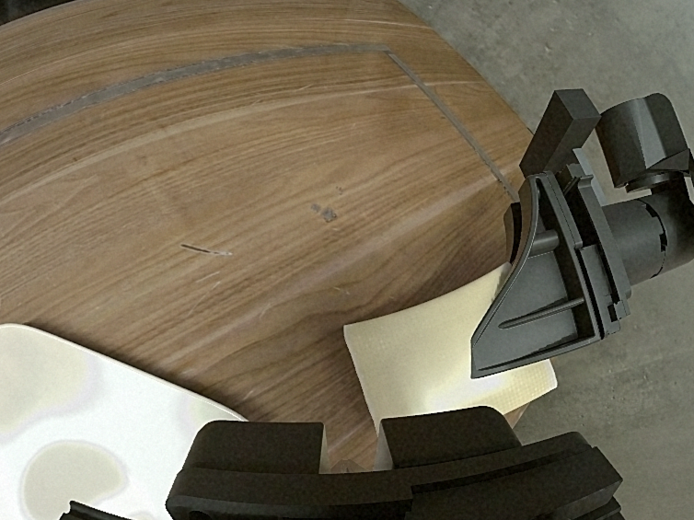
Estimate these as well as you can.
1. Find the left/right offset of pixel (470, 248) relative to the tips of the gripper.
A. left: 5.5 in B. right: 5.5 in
B.
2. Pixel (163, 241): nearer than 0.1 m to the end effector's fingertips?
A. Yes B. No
B.
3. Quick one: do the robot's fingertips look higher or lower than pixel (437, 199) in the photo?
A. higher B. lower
B.
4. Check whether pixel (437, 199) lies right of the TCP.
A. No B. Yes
B.
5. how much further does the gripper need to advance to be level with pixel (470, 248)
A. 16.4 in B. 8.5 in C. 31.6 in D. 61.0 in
B.
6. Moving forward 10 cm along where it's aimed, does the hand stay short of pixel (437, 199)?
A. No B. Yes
B.
